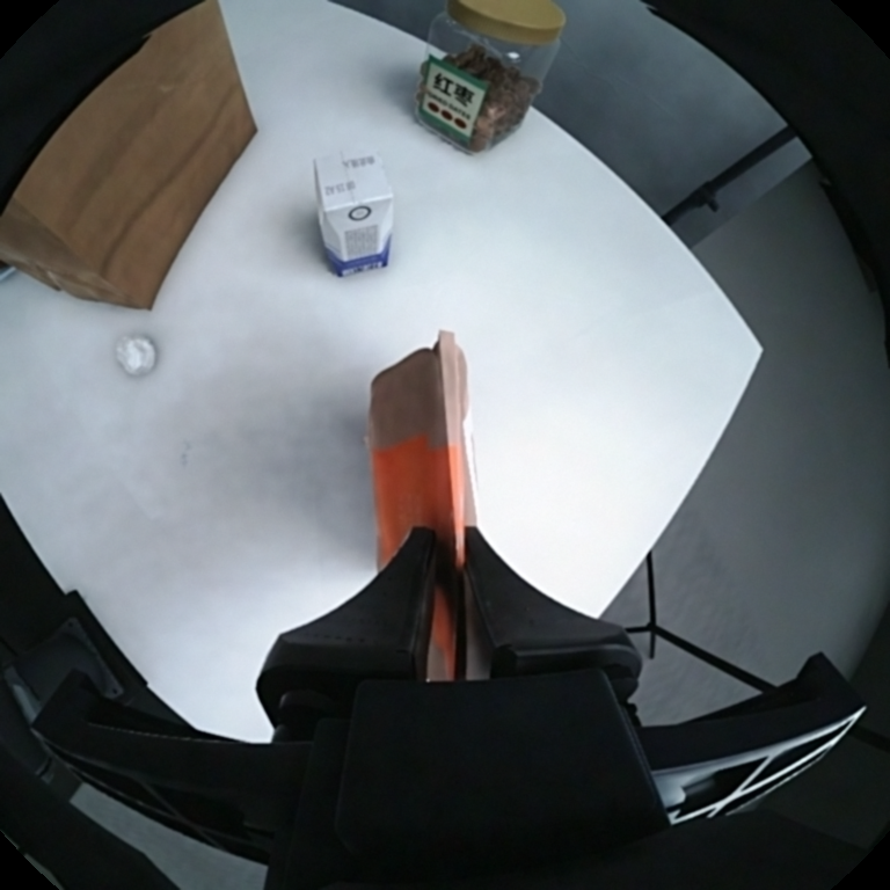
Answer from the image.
the clear jar target offset from the gripper tips: Right 2.1 cm, up 29.8 cm, forward 17.8 cm
